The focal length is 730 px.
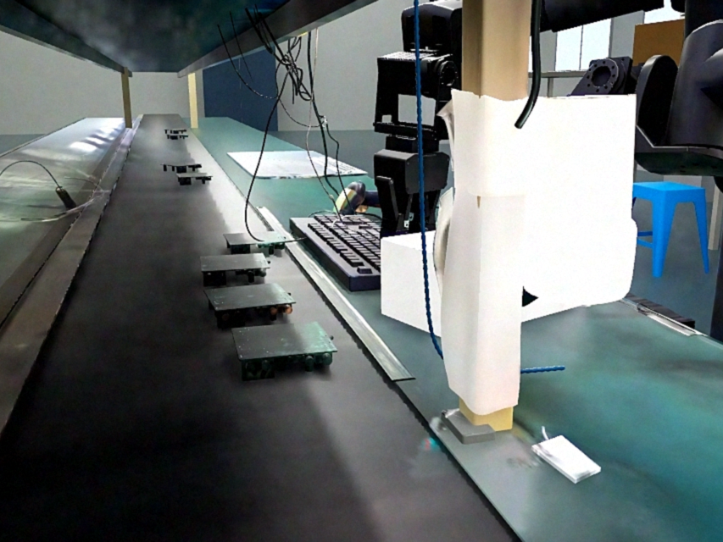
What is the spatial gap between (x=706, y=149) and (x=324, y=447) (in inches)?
15.68

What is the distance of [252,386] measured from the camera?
65.8 cm

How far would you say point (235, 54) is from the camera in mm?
1684

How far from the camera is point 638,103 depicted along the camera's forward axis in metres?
0.652

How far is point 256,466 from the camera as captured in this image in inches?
20.46

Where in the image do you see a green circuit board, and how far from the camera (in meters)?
[294, 344], 0.698 meters

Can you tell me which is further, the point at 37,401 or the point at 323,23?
the point at 323,23

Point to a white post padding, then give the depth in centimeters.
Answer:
[483, 299], 51.8 centimeters

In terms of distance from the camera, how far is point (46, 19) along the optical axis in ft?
4.163

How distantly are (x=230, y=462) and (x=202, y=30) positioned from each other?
117.2 cm

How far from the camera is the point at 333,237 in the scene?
1.137 metres

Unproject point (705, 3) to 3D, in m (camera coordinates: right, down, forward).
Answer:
(0.440, -0.342, 0.917)

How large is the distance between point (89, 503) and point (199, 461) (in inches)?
3.13

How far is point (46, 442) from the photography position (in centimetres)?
55.9

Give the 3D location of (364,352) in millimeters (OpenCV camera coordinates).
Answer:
(3, 83, 739)

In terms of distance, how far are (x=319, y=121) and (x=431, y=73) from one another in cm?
54.8

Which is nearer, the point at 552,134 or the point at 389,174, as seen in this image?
the point at 552,134

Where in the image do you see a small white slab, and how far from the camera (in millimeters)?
[561, 456], 506 millimeters

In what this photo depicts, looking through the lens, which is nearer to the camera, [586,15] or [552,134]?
[552,134]

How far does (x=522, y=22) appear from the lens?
0.479 metres
